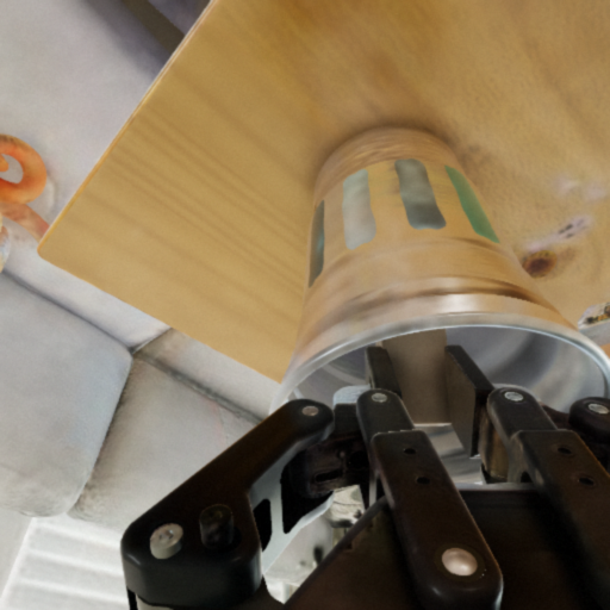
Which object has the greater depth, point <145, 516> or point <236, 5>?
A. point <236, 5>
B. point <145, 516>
A
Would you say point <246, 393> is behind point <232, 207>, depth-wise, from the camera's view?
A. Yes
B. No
A
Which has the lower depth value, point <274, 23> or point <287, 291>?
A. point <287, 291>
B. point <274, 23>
B
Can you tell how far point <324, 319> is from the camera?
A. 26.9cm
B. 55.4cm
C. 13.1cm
C
